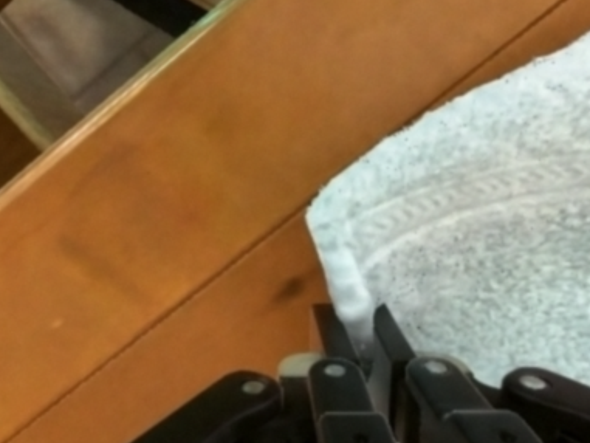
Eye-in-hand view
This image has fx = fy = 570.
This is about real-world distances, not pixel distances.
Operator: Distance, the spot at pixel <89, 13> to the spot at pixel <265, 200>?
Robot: 94.0 centimeters.
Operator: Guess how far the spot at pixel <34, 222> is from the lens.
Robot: 23.0 centimeters.
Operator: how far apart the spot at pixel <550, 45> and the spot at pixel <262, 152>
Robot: 12.5 centimeters.
